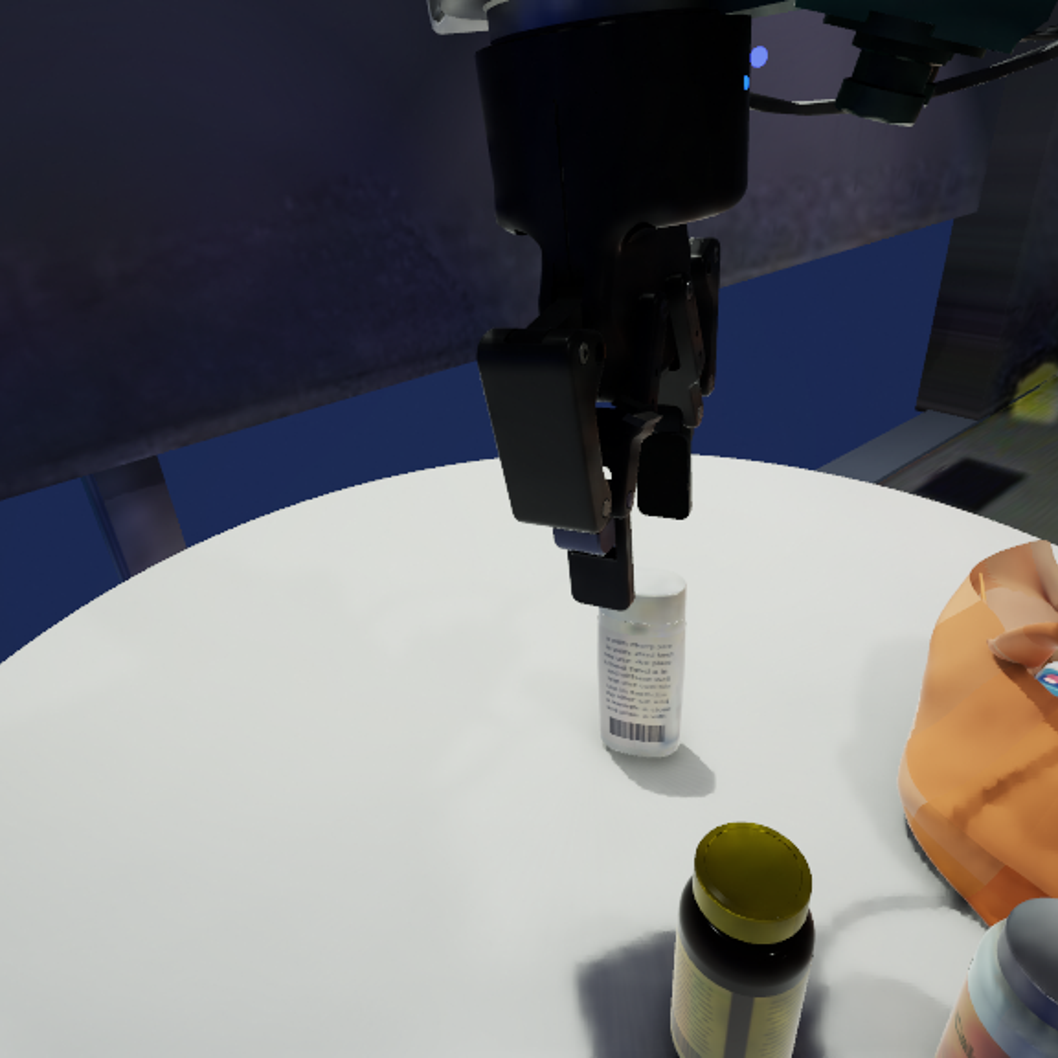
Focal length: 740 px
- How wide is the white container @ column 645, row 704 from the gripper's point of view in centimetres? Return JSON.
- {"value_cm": 4.9}
